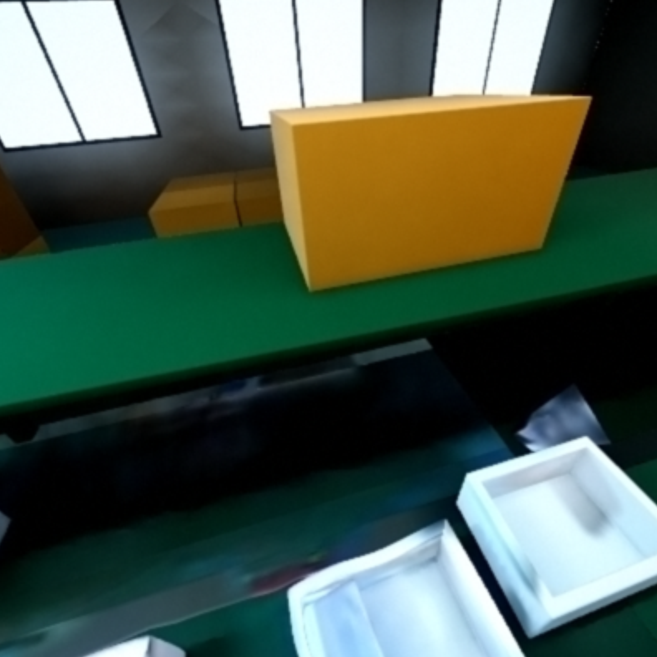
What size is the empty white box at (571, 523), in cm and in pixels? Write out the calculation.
True size: about 28.2 cm
Opposite edges: (490, 567), (638, 488)
Size in pixels = sqrt((638 - 490)^2 + (567 - 488)^2) = 168 px
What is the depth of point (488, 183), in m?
0.441
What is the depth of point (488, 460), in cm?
69.3
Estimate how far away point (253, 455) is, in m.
0.734
